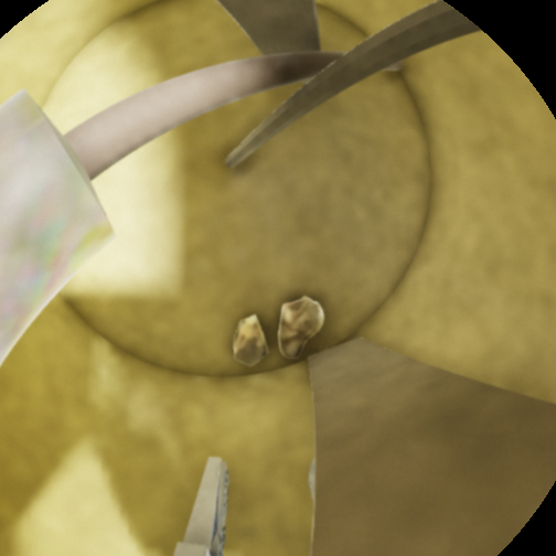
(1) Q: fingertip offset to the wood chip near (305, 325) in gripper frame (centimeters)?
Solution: right 2.6, up 4.1 and forward 7.0
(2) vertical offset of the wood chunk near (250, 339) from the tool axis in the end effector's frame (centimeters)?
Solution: up 3.2
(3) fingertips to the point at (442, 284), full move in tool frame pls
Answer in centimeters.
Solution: right 10.9, up 6.9 and forward 4.7
